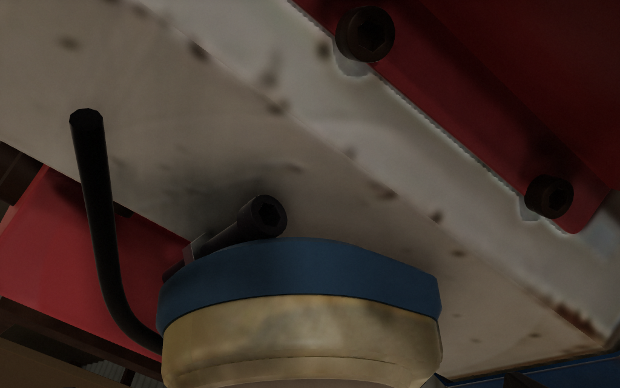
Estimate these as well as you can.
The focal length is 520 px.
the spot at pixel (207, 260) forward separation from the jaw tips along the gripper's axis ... 0.4 inches
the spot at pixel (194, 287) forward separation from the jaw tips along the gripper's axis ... 0.3 inches
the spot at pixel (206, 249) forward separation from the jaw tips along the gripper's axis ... 1.1 inches
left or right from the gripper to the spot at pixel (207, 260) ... left
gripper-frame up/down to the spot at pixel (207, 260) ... up: 1.2 inches
